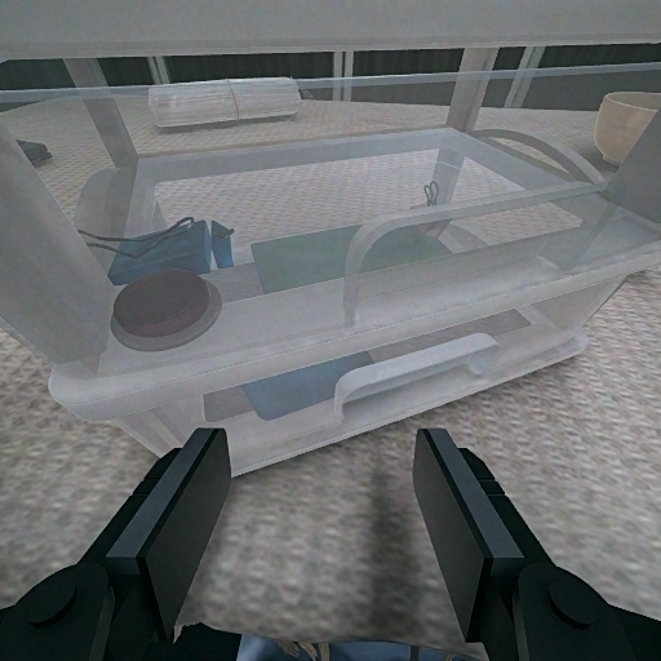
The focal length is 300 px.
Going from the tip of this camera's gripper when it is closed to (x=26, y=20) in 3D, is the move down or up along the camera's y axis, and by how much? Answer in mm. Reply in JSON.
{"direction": "up", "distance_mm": 65}

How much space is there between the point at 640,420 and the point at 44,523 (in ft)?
0.816

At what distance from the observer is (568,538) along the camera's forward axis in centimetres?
10.5

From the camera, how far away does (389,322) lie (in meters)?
0.078

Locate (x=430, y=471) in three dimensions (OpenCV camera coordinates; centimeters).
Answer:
(2.5, 3.5, 7.4)

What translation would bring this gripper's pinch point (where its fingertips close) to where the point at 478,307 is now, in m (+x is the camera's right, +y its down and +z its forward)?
(0.046, -0.044, 0.002)

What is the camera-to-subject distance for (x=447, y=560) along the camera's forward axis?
6.4cm

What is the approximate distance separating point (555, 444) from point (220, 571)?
0.460 feet

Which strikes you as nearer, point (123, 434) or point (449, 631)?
point (449, 631)

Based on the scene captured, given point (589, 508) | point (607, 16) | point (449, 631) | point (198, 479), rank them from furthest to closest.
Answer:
point (589, 508) > point (449, 631) > point (198, 479) > point (607, 16)

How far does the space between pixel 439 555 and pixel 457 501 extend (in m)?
0.020

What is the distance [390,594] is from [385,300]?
0.094m

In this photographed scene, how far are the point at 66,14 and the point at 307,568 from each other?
0.131 meters

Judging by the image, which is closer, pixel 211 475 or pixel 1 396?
pixel 211 475

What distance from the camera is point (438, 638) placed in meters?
0.090

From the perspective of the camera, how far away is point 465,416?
0.448 feet

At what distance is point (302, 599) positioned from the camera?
3.73 inches

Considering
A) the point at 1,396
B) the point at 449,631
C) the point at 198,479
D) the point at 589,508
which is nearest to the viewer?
the point at 198,479

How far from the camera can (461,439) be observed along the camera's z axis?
12.9cm

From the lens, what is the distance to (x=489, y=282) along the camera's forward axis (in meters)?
0.089

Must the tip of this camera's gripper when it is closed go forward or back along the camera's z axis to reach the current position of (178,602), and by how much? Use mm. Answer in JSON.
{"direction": "back", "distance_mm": 25}

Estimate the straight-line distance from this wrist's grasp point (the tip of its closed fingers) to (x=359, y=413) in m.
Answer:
0.045

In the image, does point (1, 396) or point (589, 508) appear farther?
point (1, 396)

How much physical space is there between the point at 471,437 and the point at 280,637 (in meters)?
0.099

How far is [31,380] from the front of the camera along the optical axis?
14.7 cm

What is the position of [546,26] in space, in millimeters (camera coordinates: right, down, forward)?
(29, -41, 40)

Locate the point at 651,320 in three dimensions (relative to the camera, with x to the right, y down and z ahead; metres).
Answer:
(0.194, -0.006, 0.179)
